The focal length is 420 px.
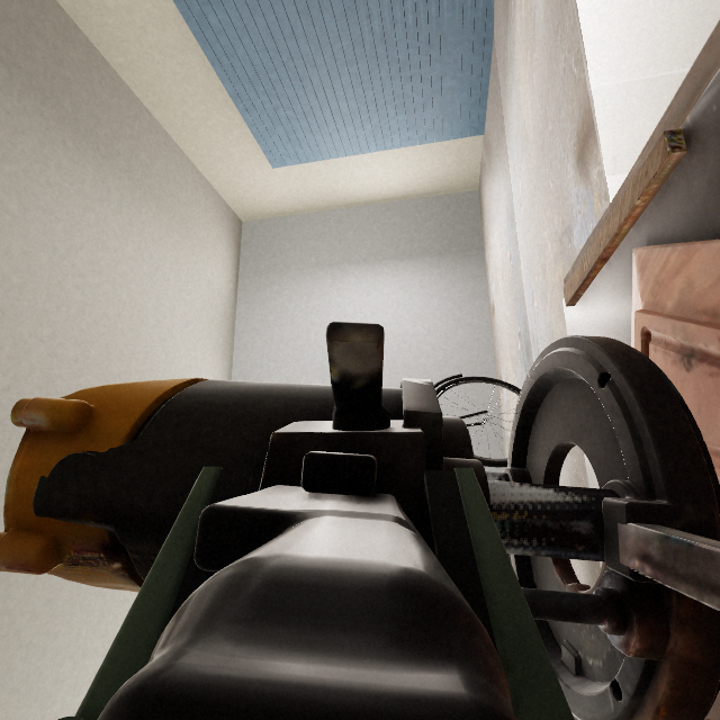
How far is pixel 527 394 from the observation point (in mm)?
232

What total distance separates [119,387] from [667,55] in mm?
434

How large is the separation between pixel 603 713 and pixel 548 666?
0.349ft

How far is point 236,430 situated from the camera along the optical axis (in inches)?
6.35

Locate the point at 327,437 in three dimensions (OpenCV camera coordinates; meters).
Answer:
(-0.010, 0.023, 0.128)

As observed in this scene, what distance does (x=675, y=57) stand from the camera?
30.8 cm

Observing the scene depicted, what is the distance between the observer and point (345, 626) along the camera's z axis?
0.096 ft

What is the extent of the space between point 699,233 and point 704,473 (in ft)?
0.633

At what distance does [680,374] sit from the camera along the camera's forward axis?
0.768 ft

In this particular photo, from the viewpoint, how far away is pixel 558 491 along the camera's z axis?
0.438 feet

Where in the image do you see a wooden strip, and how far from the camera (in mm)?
(667,144), 255 mm

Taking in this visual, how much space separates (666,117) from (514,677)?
0.355 metres

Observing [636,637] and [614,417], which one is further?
[614,417]

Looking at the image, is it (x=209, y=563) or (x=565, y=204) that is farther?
(x=565, y=204)

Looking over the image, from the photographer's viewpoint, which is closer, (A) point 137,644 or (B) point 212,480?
(A) point 137,644

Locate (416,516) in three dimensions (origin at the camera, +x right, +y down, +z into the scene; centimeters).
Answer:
(1.5, 4.2, 11.3)

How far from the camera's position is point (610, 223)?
0.344 m

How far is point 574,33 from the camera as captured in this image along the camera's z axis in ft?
3.934
